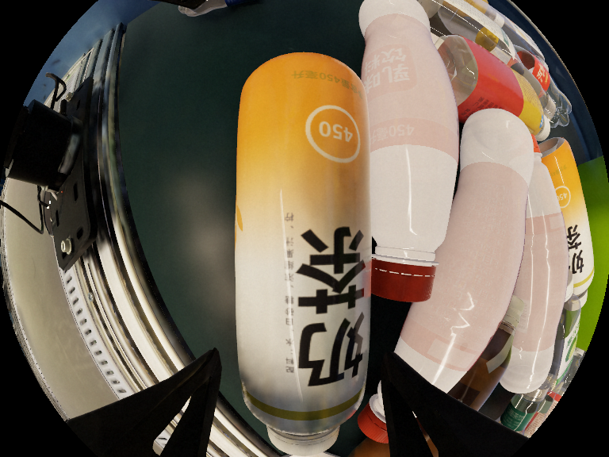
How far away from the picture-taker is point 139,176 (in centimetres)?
11.7

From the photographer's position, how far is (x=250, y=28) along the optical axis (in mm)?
125

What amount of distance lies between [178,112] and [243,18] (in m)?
0.122

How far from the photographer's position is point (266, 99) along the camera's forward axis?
6.2cm

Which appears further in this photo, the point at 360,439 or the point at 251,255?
the point at 360,439

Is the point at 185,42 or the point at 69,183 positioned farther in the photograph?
the point at 185,42

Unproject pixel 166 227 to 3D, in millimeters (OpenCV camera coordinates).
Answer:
(-87, -1, 115)

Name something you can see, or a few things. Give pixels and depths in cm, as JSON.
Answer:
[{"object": "milk tea plastic bottle", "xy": [300, 268], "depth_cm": 5.8}]

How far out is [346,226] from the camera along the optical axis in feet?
0.204

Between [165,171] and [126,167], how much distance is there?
0.146 ft

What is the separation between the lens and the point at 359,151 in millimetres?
67

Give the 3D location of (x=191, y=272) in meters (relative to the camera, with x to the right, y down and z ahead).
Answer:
(-0.068, 0.027, 0.114)

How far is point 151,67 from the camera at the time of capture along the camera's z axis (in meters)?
0.123

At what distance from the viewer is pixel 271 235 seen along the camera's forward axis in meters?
0.060

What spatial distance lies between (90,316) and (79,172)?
12.8 cm

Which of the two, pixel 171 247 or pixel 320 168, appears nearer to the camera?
pixel 320 168

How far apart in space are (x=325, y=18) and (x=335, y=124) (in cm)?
17.3

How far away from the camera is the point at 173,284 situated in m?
0.113
